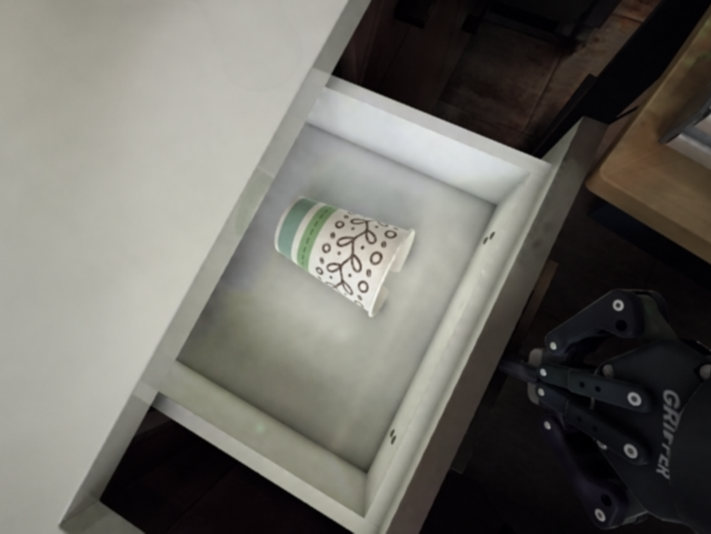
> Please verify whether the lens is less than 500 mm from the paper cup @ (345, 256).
yes
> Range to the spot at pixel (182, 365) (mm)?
around 390 mm
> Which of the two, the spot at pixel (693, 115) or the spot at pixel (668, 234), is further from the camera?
the spot at pixel (668, 234)
